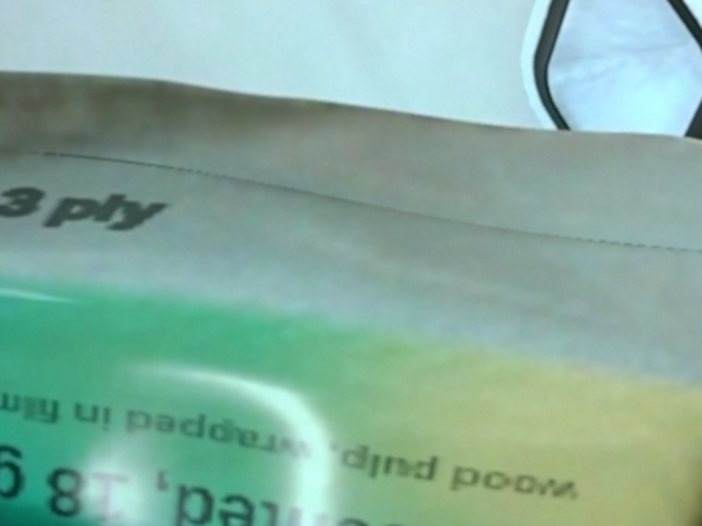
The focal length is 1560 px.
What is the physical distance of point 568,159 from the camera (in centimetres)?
8.5

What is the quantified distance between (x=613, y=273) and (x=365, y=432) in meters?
0.015

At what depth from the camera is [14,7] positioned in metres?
0.584

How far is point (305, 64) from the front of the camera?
0.580 meters

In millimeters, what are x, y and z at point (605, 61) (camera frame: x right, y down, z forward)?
(75, -60, 469)

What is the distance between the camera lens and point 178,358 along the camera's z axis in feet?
0.232

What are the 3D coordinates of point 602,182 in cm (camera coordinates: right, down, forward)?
(1.3, -0.4, 8.3)

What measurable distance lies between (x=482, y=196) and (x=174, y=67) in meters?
0.509

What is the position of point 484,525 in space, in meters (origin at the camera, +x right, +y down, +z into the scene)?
(0.006, 0.012, 0.072)

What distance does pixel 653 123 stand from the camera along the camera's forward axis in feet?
1.512

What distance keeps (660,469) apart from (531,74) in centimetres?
41.9

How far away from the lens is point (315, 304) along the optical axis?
0.229 ft

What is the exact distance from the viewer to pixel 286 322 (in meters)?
0.070

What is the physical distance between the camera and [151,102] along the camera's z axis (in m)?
0.087

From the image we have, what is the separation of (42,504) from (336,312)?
18mm

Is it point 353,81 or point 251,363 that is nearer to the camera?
point 251,363

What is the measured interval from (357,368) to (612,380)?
0.011 m

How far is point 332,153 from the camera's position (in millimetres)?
83
